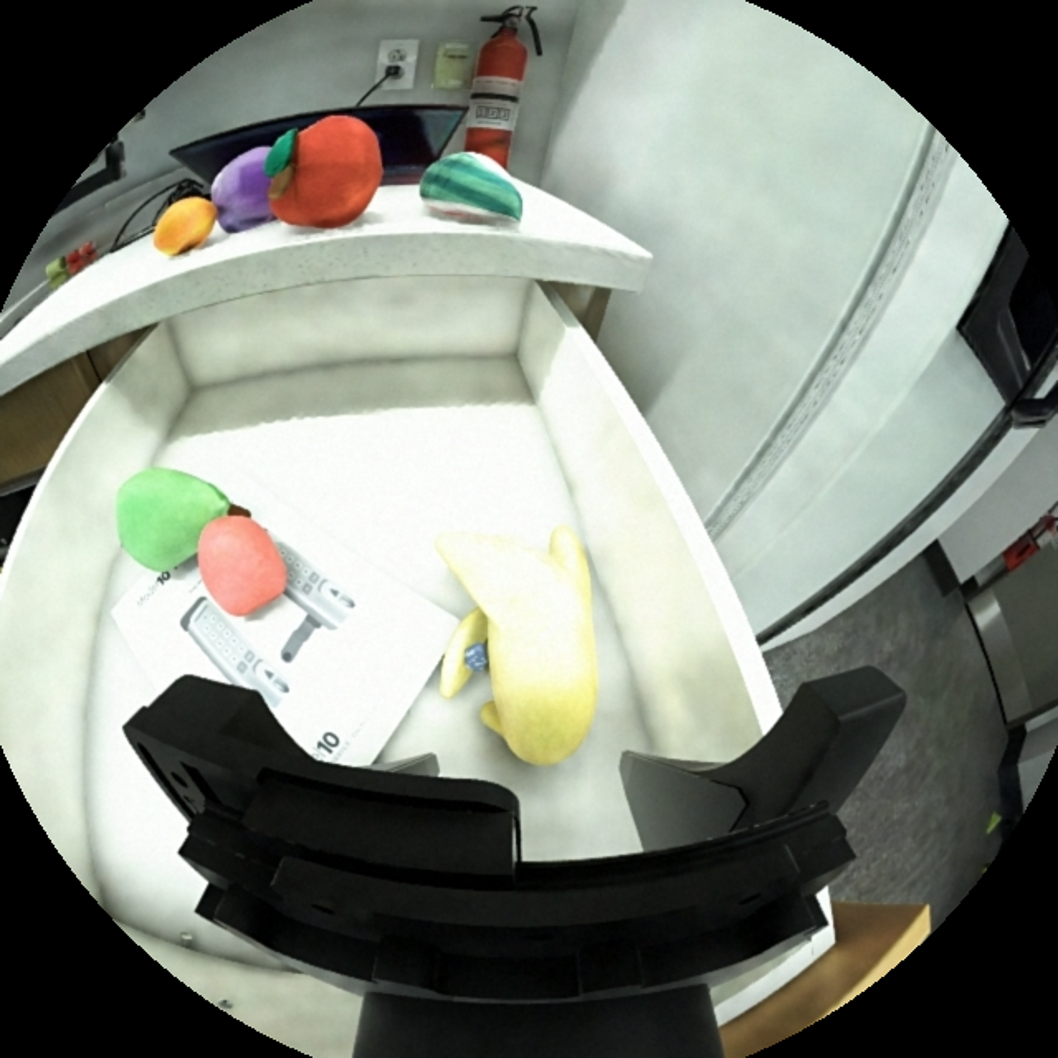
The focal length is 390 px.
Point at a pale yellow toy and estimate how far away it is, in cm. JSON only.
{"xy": [551, 705], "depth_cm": 14.8}
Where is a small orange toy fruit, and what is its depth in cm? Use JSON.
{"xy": [190, 240], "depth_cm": 14.5}
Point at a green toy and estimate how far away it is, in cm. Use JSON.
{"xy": [162, 539], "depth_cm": 16.2}
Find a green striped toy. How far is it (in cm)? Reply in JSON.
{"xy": [463, 177], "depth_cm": 16.1}
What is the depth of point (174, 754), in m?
0.03
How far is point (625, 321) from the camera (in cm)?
38.7
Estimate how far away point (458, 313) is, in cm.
33.2
